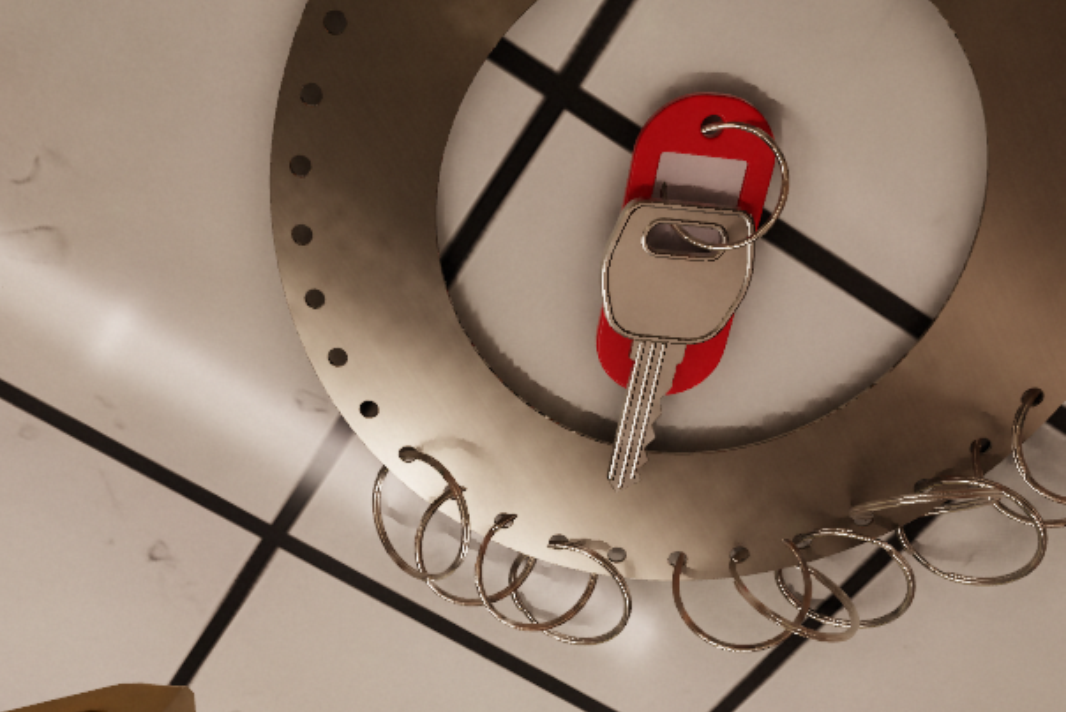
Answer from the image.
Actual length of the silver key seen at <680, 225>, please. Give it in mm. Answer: About 68mm.
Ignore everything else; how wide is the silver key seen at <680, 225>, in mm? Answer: About 24mm.
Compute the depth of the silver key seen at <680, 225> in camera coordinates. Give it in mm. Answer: About 175mm.
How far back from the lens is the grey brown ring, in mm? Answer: About 167mm.
